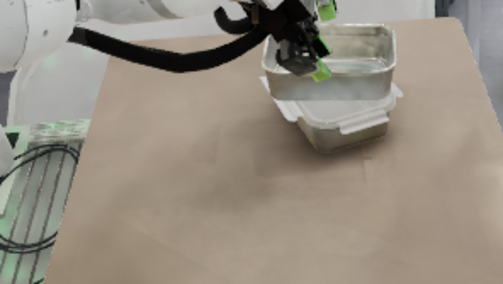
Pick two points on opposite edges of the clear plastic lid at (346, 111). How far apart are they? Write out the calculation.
True size ~ 14.8 cm
Opposite edges: (285, 118), (393, 106)
Size in the image = sqrt((393 - 285)**2 + (118 - 106)**2) = 109 px
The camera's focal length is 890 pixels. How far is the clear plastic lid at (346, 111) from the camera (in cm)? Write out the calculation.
Depth = focal length * true size / size in the image = 890 * 14.8 / 109 = 120.8 cm
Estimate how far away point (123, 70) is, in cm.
148.6
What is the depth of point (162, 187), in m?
1.210
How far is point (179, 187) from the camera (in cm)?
120.7
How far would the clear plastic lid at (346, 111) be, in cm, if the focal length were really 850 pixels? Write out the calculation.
Depth = focal length * true size / size in the image = 850 * 14.8 / 109 = 115.4 cm
